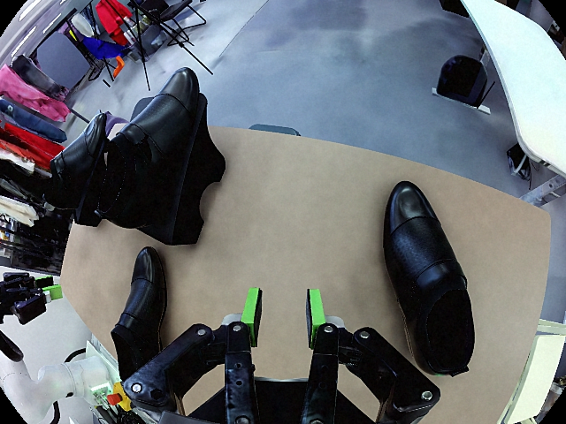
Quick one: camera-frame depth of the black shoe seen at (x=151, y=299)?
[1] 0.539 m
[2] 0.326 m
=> 2
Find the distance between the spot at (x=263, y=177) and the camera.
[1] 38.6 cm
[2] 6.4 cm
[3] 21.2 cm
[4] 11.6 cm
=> 1
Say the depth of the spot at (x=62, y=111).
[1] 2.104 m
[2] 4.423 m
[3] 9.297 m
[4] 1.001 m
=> 4
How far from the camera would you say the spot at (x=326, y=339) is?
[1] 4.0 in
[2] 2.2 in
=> 1
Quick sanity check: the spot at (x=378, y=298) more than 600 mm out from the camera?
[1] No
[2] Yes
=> 1
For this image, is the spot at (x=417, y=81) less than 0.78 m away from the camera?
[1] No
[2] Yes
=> 1
